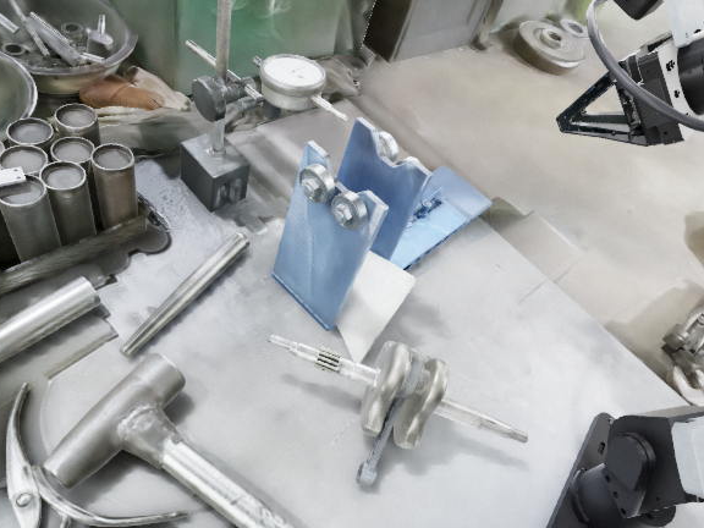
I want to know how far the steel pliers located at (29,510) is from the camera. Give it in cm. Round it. 38 centimeters
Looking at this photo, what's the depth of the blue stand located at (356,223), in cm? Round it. 42 centimeters
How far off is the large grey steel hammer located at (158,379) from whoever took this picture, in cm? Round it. 43 centimeters
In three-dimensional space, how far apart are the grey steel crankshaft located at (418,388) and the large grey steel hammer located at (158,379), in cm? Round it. 22 centimeters
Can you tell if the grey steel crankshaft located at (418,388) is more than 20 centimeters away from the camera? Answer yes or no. yes
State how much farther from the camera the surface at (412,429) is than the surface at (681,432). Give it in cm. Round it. 7 centimeters
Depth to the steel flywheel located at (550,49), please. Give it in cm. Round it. 108 centimeters
